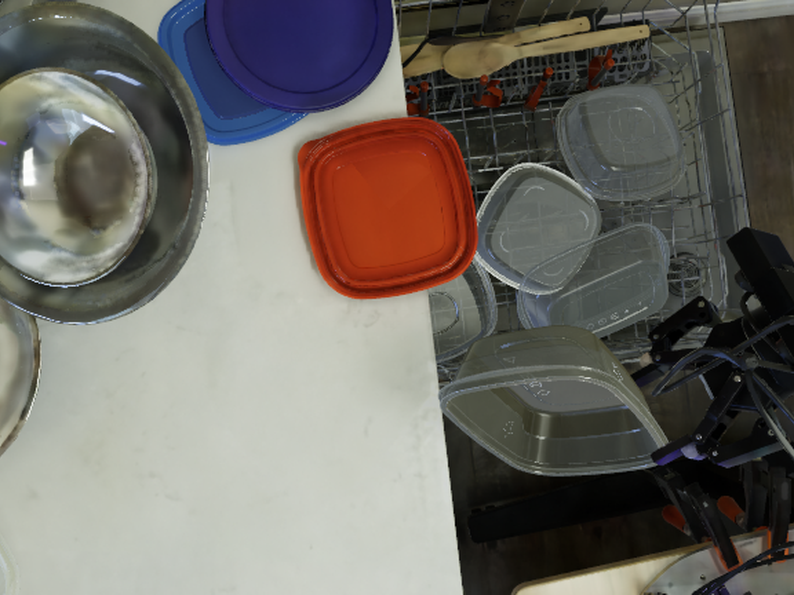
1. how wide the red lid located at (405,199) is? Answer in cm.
17.2 centimeters
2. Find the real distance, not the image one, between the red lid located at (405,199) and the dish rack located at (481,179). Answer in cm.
45.1 centimeters
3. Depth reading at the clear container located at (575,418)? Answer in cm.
83.9 centimeters
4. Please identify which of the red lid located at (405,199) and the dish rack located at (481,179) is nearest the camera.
the red lid
